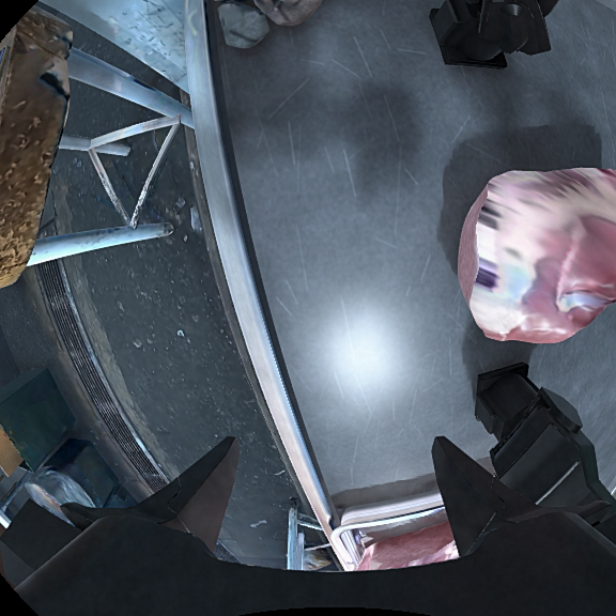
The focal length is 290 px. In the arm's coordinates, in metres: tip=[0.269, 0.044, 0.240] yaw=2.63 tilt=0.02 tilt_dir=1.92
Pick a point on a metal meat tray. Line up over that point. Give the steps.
Metal meat tray: at (366, 522)
Going straight down, the gripper lands at: (332, 318)
Offset right in the picture ~ 0.043 m
Offset up in the picture ~ -0.265 m
Picture right, in the arm's axes = (cos(yaw), sin(yaw)) = (cos(2.63), sin(2.63)) = (-0.872, 0.490)
Picture up, in the arm's axes = (-sin(yaw), cos(yaw)) = (-0.490, -0.872)
Move = offset right * picture right + offset up * picture up = 0.043 * (-0.872, 0.490) + (-0.265) * (-0.490, -0.872) = (0.092, 0.252) m
Target = tip + move = (0.269, 0.044) + (0.092, 0.252) = (0.361, 0.296) m
Length of the move = sqrt(0.092**2 + 0.252**2) = 0.268 m
Lined up already (within 0.02 m)? 0.268 >= 0.02, so no
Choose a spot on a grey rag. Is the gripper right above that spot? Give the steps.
Grey rag: at (243, 27)
Going straight down, the gripper lands at: (332, 318)
Offset right in the picture ~ -0.076 m
Offset up in the picture ~ 0.269 m
Picture right, in the arm's axes = (cos(yaw), sin(yaw)) = (cos(2.63), sin(2.63)) = (-0.872, 0.490)
Picture up, in the arm's axes = (-sin(yaw), cos(yaw)) = (-0.490, -0.872)
Move = offset right * picture right + offset up * picture up = -0.076 * (-0.872, 0.490) + 0.269 * (-0.490, -0.872) = (-0.066, -0.272) m
Target = tip + move = (0.269, 0.044) + (-0.066, -0.272) = (0.203, -0.228) m
Length of the move = sqrt((-0.066)**2 + (-0.272)**2) = 0.280 m
Lined up (within 0.02 m)? 0.280 >= 0.02, so no
